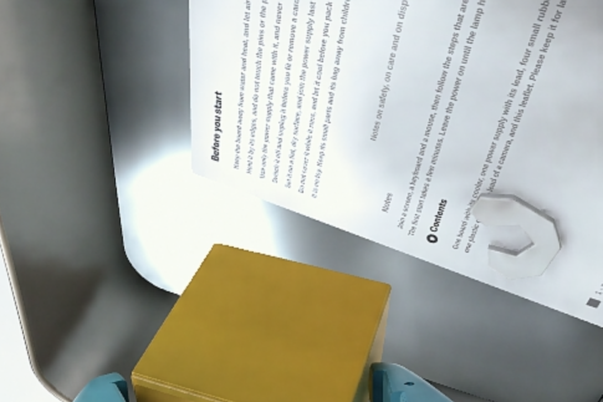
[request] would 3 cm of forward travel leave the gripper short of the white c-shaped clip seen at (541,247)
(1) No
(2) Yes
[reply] (2) Yes
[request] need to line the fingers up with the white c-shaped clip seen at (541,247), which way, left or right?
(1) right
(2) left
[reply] (1) right
